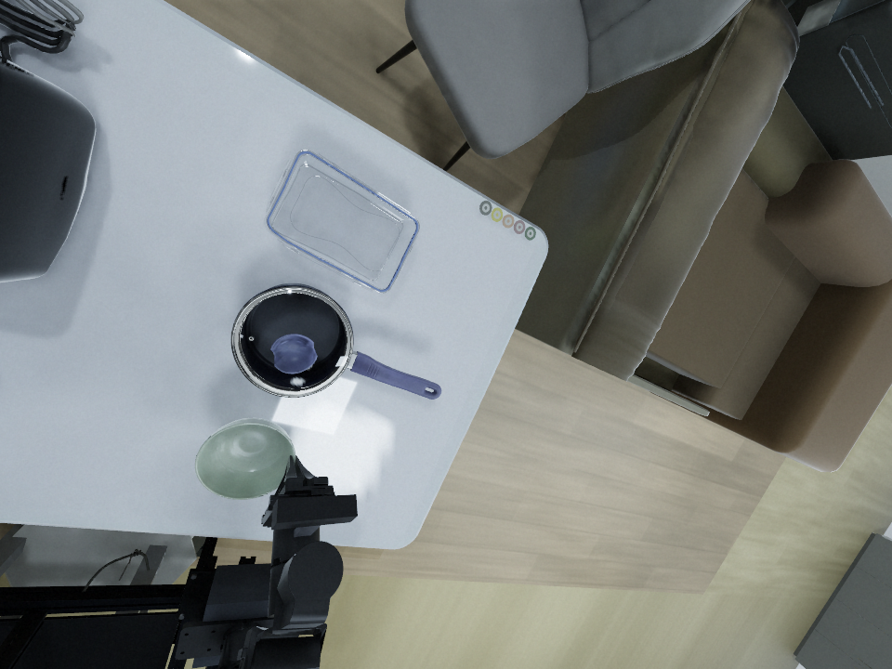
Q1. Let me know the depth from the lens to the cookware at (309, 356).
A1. around 0.495 meters

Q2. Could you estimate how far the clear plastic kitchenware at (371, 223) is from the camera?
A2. around 0.527 meters

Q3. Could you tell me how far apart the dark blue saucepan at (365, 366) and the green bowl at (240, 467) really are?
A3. around 0.260 meters

